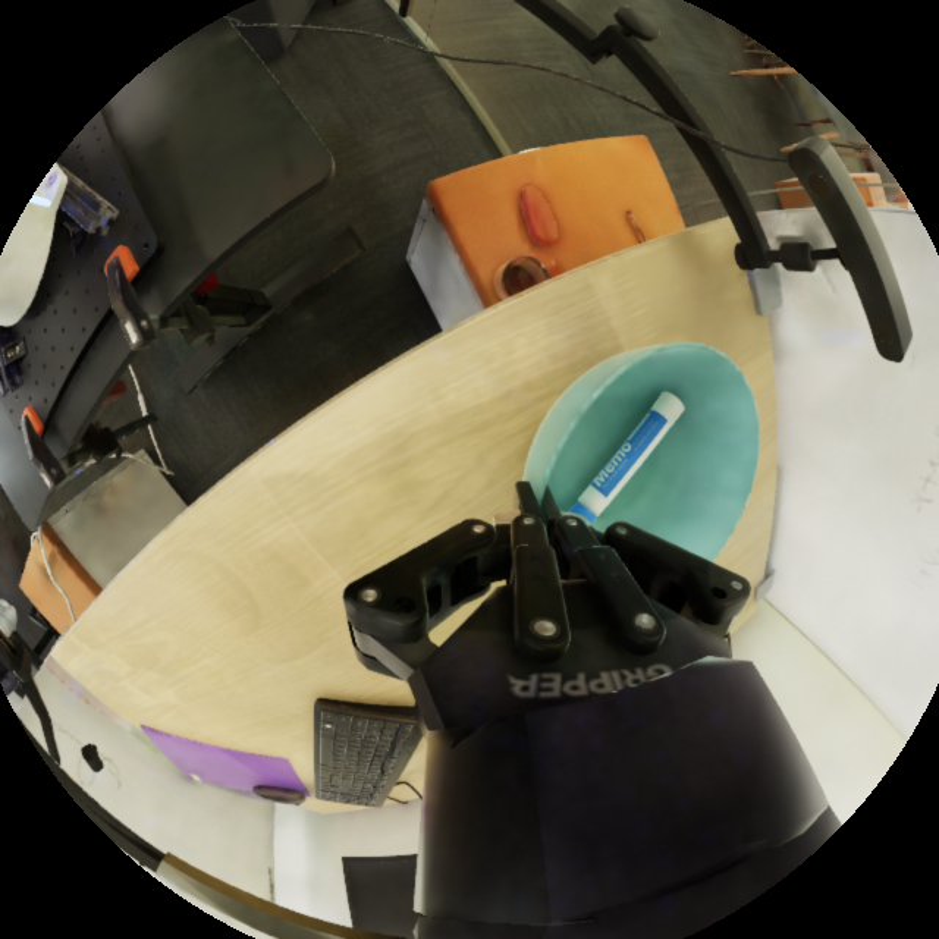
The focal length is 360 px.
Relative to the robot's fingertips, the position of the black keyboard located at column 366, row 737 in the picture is lower.
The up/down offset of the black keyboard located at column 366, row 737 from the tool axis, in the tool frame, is 367 millimetres down.
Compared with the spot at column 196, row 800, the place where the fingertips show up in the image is higher.
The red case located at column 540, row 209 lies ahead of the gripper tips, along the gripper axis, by 318 millimetres.
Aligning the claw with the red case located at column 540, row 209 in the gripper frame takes 63 millimetres right and 257 millimetres up.
